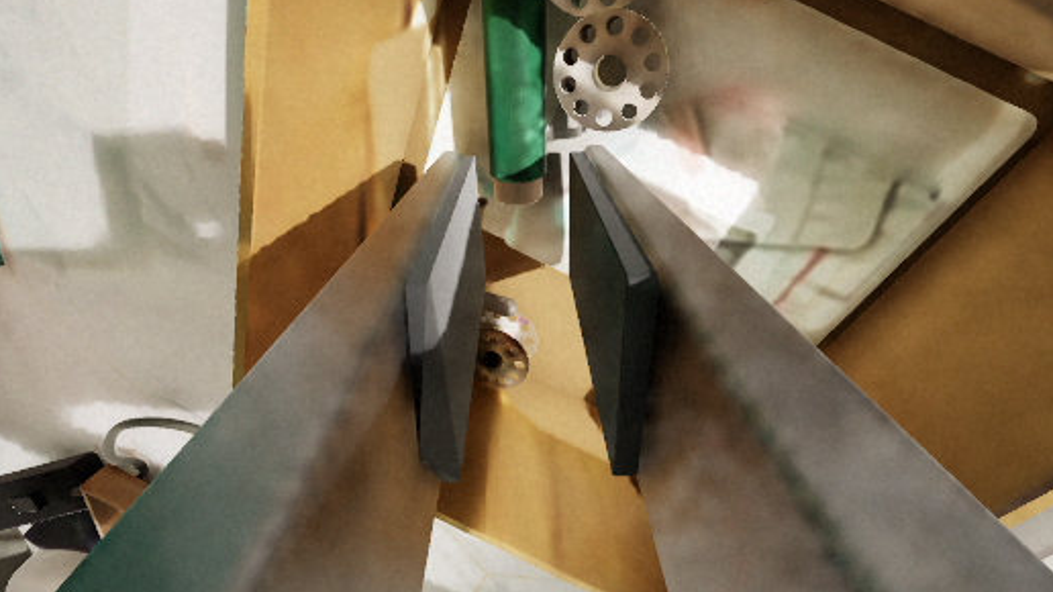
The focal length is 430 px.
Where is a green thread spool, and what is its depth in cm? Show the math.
Location: (519, 158)
Edges: (483, 49), (546, 47)
Apparent size = √((546 − 483)² + (49 − 47)²) = 63 px
Actual size ≈ 1.2 cm
Distance from the camera = focal length × actual size / apparent size = 430 × 1.2 / 63 = 8.2 cm
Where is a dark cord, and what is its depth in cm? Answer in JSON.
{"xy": [113, 458], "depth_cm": 20.0}
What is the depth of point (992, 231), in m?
0.081
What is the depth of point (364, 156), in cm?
9.1
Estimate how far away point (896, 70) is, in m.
0.078
